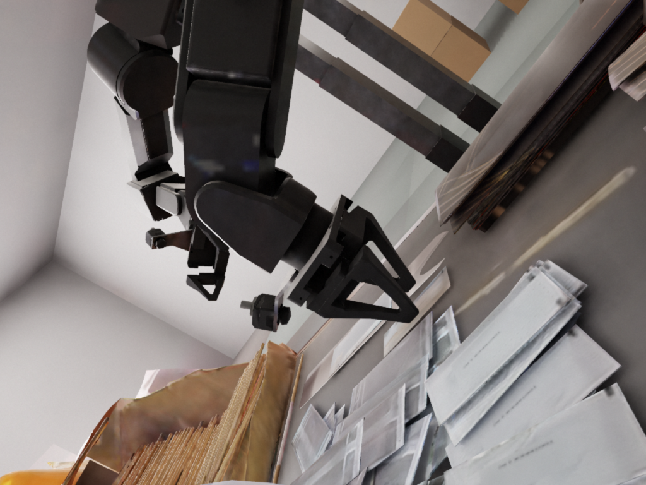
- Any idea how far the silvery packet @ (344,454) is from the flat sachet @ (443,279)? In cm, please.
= 15.9
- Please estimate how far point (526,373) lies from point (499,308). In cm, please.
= 3.8
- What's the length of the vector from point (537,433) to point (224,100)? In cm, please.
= 27.0
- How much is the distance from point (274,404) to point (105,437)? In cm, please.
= 45.0
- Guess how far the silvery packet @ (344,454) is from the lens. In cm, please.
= 31.7
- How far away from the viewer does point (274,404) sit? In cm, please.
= 58.0
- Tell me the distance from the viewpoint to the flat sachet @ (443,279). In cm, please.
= 36.4
